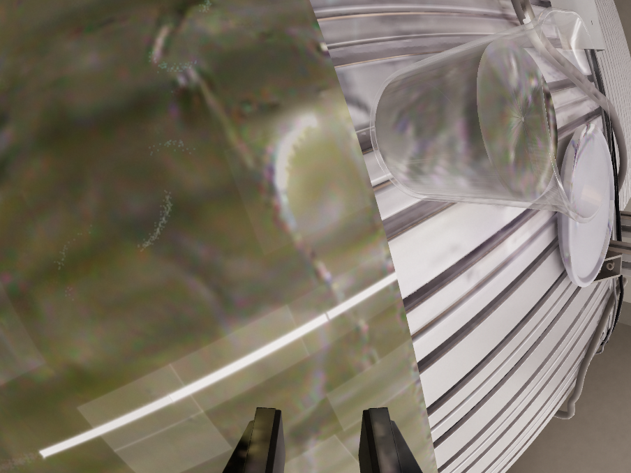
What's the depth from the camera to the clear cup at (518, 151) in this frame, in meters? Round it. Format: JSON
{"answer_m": 0.07}
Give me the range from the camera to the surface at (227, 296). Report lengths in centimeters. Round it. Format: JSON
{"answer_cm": 12}
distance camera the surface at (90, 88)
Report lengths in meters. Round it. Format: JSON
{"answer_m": 0.09}
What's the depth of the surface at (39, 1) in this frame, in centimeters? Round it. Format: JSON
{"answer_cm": 7}
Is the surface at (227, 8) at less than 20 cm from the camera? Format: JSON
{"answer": true}
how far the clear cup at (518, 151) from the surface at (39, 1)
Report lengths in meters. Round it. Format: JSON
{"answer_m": 0.17}
